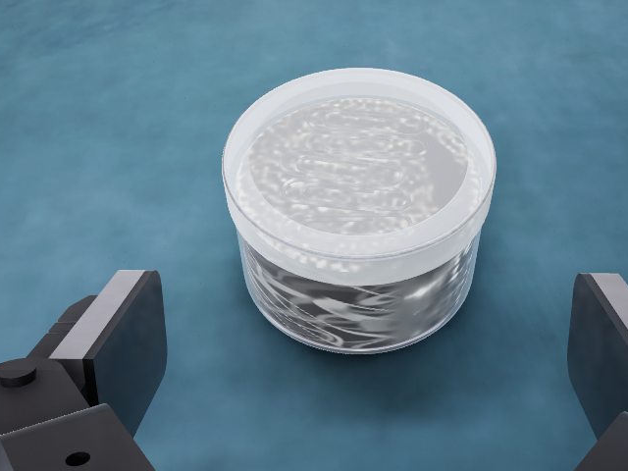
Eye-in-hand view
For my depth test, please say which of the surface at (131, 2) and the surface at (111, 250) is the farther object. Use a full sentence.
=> Between the surface at (131, 2) and the surface at (111, 250), the one lying at greater depth is the surface at (131, 2).
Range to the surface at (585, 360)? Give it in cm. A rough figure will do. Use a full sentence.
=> Relative to the camera, the surface at (585, 360) sits at a depth of 14 centimeters.
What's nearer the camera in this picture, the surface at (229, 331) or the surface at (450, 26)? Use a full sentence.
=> Of the surface at (229, 331) and the surface at (450, 26), the one in front from the camera's view is the surface at (229, 331).
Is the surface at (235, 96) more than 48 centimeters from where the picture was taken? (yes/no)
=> No
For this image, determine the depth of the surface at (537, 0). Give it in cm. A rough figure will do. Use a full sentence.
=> The depth of the surface at (537, 0) is 27 centimeters.
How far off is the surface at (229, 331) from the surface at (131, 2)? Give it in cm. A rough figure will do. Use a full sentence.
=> The straight-line distance between the surface at (131, 2) and the surface at (229, 331) is 15 centimeters.
